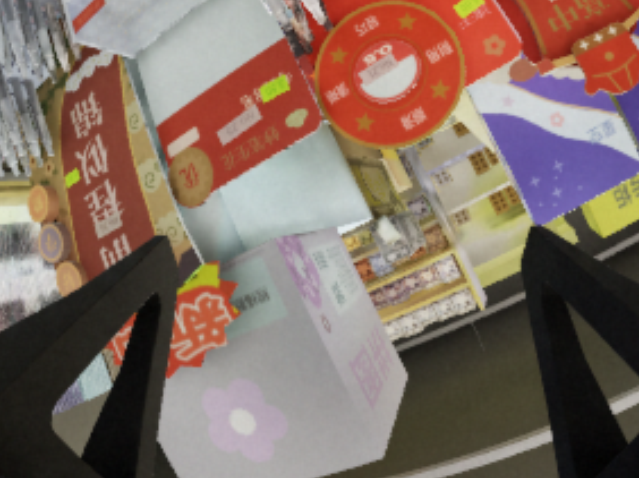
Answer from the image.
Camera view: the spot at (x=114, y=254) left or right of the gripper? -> left
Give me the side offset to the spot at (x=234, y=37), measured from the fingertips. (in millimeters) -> left by 89 millimetres
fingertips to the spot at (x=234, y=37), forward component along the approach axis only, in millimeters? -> 295 millimetres
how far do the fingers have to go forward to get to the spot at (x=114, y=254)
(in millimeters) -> 206 millimetres
